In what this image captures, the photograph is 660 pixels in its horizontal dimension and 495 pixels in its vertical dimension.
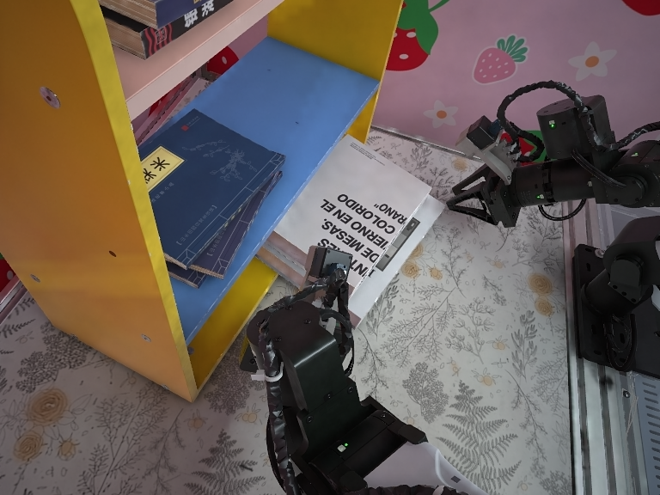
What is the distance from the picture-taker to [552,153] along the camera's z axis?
23.33 inches

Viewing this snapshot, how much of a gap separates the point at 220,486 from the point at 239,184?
1.052ft

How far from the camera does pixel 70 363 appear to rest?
54.5 cm

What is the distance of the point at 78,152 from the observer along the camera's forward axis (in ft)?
0.82

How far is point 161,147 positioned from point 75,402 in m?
0.30

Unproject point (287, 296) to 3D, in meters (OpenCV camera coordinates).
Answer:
(-0.030, 0.035, 0.336)

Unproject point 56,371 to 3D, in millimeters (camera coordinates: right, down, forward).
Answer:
(-312, 142, 537)

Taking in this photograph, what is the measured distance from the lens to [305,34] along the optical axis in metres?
0.71

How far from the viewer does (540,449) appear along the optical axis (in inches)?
22.19

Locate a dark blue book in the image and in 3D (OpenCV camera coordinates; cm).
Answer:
(207, 260), at (-12.0, 1.3, 46.2)

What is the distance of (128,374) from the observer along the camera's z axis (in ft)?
1.79

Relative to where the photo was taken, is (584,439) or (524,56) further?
(524,56)

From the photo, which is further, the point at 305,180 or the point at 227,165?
the point at 305,180

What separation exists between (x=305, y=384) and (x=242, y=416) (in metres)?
0.25

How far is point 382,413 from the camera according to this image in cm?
35.2

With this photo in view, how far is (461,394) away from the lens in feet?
1.94

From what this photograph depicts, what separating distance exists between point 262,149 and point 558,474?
0.51 meters

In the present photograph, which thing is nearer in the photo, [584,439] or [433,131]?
[584,439]
